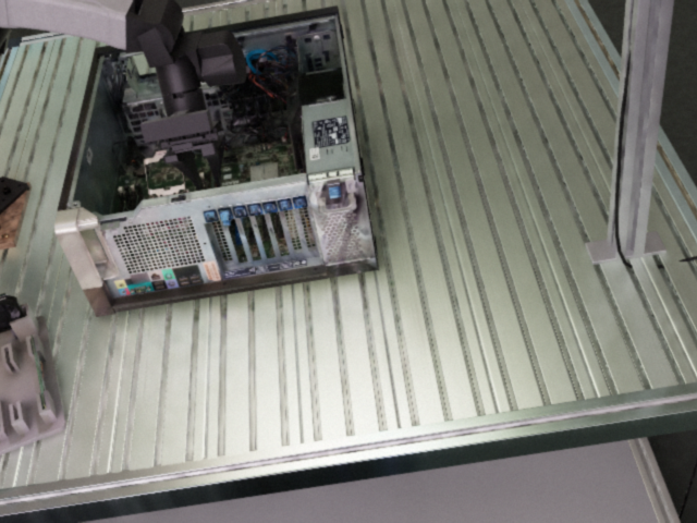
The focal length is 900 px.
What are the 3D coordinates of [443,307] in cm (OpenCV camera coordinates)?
(12.9, 6.3, 122.0)

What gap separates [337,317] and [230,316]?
15.1cm

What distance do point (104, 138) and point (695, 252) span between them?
0.908 metres

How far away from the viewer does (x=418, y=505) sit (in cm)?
177.8

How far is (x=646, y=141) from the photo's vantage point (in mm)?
1098

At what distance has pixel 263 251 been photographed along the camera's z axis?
128.2 centimetres

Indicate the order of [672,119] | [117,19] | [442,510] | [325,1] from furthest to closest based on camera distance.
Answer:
[672,119] → [325,1] → [442,510] → [117,19]

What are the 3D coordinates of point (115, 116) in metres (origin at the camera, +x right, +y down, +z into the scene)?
(-0.397, -0.248, 1.532)

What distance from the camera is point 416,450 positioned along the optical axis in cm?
106.6

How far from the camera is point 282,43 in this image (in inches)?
59.15

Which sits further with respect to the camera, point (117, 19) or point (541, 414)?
point (117, 19)

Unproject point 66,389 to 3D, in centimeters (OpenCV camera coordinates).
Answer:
(-38.0, 17.3, 121.0)

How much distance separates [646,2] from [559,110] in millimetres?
549

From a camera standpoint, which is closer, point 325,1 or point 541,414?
point 541,414

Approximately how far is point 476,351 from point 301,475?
0.274m

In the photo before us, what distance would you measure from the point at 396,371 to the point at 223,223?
0.302m

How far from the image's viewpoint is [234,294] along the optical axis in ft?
4.247

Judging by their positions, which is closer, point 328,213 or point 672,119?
point 328,213

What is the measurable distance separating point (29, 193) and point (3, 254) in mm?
138

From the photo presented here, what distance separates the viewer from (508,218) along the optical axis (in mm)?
1327

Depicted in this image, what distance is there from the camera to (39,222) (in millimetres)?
1479

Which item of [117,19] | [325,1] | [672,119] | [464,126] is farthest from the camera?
[672,119]

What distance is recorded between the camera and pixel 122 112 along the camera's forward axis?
1.523m
